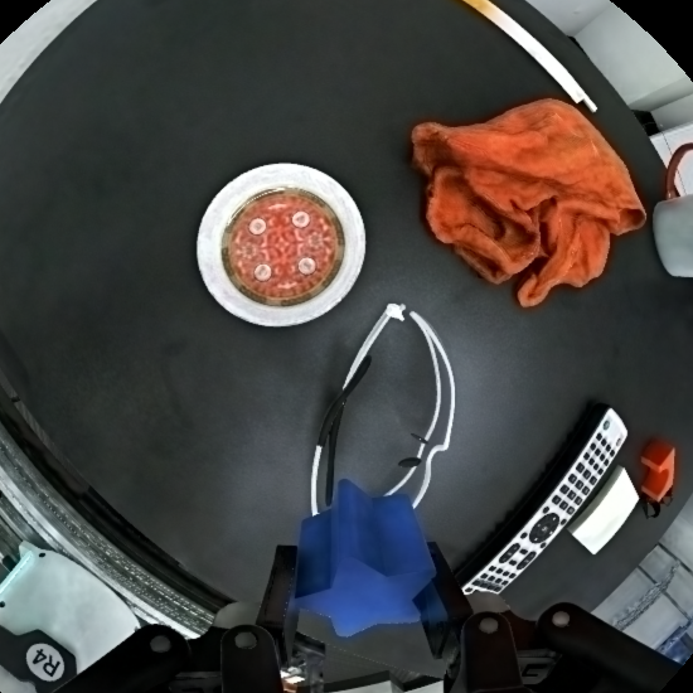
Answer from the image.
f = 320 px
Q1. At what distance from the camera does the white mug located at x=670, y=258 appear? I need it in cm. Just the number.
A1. 17.3

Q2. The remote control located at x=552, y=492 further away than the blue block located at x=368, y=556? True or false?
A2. True.

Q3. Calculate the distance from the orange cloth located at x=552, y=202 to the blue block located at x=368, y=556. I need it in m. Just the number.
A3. 0.205

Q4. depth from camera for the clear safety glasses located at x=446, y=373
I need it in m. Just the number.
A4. 0.171

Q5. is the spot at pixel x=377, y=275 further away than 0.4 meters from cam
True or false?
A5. False.

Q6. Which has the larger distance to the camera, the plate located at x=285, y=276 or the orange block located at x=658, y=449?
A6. orange block

